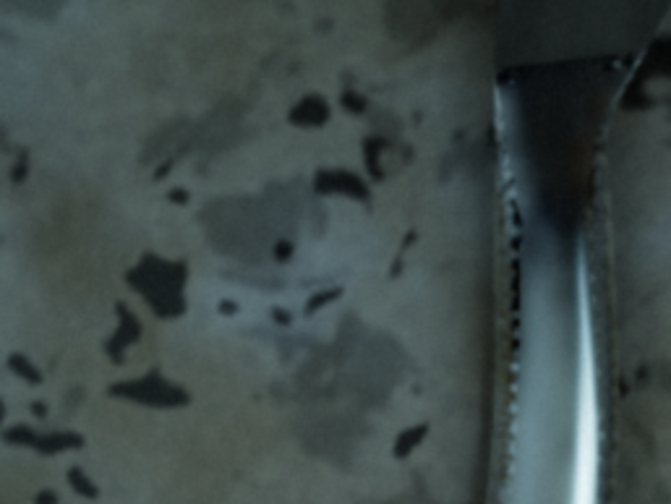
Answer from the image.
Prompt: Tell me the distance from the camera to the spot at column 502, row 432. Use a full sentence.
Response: The depth at the spot at column 502, row 432 is 17.5cm.

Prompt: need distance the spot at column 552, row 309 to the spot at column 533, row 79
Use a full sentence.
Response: Taking depth into account, the spot at column 552, row 309 and the spot at column 533, row 79 are 2.5cm apart.

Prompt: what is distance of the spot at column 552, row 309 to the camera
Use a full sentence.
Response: The photo places the spot at column 552, row 309 at a depth of 16.8cm.

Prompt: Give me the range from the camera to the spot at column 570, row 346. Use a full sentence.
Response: The z-distance from the camera to the spot at column 570, row 346 is 16.9cm.

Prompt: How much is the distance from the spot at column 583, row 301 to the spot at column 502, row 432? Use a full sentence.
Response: distance from the spot at column 583, row 301 to the spot at column 502, row 432 is roughly 1.8cm

